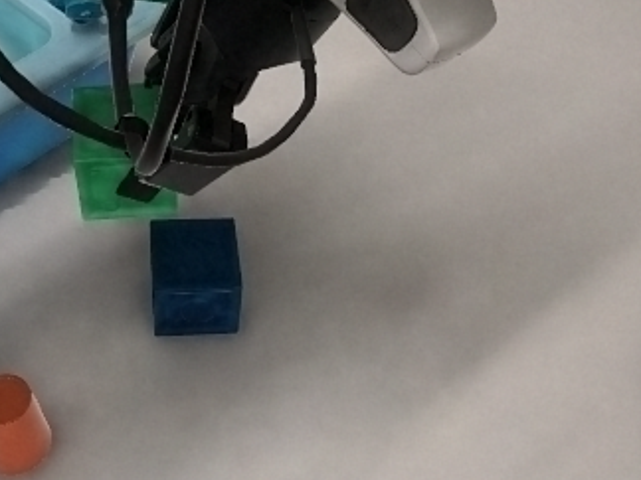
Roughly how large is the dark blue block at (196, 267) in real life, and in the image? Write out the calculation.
Real size: about 7.5 cm
Endpoints: (195, 219), (198, 335)
Apparent size = sqrt((198 - 195)^2 + (335 - 219)^2) = 116 px
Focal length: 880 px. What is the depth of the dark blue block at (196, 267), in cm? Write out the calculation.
Depth = focal length * real size / apparent size = 880 * 7.5 / 116 = 56.9 cm
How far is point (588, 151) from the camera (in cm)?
69.2
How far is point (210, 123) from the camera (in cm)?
39.6
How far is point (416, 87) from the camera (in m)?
0.733
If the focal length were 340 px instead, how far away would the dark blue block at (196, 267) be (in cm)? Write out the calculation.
Depth = focal length * real size / apparent size = 340 * 7.5 / 116 = 22.0 cm
